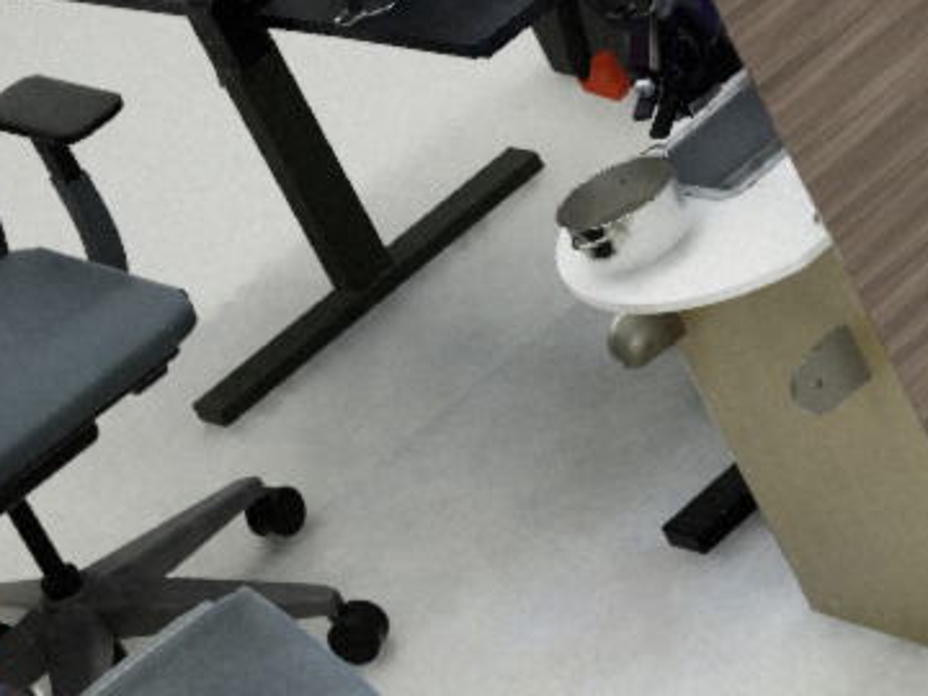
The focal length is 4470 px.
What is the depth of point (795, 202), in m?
4.37
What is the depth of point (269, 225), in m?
6.33
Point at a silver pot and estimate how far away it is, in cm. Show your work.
Pixel: (625, 194)
Endpoints: (572, 240), (679, 187)
Size in pixels = sqrt((679 - 572)^2 + (240 - 187)^2) = 119 px
True size ≈ 11.8 cm
Distance = focal length * true size / size in pixels = 4470 * 11.8 / 119 = 443.2 cm
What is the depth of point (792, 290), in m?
4.41
